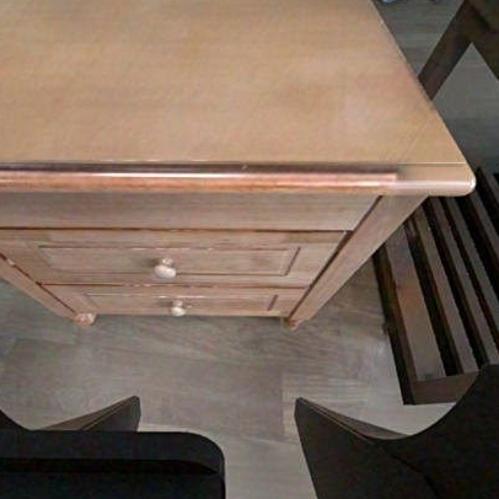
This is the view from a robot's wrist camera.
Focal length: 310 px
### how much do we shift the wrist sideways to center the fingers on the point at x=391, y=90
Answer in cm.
Probably 15.4 centimeters to the right.

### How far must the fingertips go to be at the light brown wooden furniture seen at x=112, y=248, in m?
Close to 0.246 meters.

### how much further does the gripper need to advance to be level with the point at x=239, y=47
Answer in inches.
9.9 inches.

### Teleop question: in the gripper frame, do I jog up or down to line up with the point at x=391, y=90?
For pointing at the point at x=391, y=90, the required vertical shift in the gripper's frame is up.

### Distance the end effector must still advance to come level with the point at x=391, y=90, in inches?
7.6 inches in the pointing direction.

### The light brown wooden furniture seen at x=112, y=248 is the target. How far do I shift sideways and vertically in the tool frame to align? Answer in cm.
Shift 11.8 centimeters to the left and 2.9 centimeters down.

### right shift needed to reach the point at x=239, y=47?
yes

